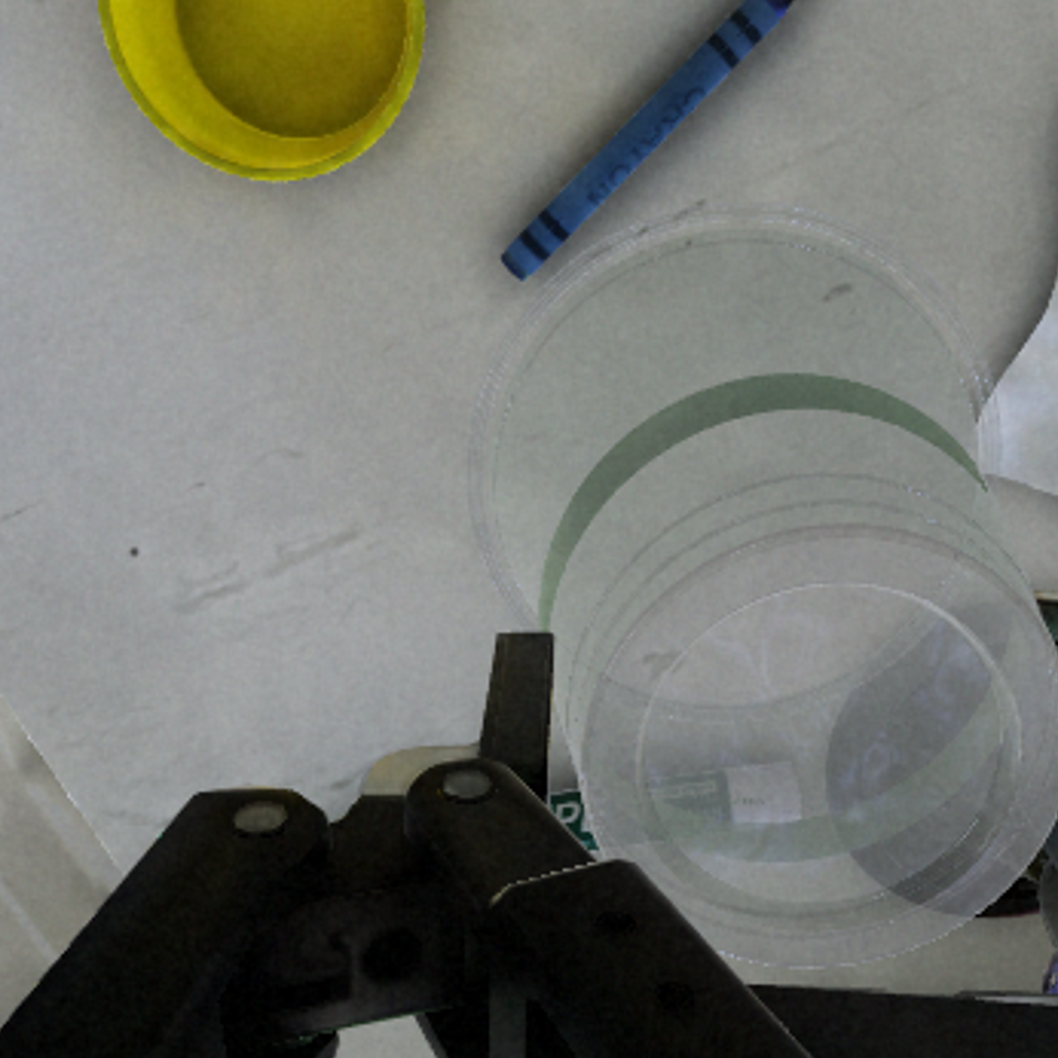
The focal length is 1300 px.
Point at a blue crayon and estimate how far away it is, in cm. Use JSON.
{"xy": [591, 178], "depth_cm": 26.9}
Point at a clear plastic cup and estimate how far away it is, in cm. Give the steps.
Pixel: (726, 460)
Edge pixels: (554, 640), (1008, 526)
Span in pixels = √((1008 − 554)² + (640 − 526)²) = 468 px
True span ≈ 5.3 cm
Depth = focal length × true span / span in pixels = 1300 × 5.3 / 468 = 14.7 cm
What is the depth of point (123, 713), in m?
0.33
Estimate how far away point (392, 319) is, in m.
0.29
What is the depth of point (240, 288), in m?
0.28
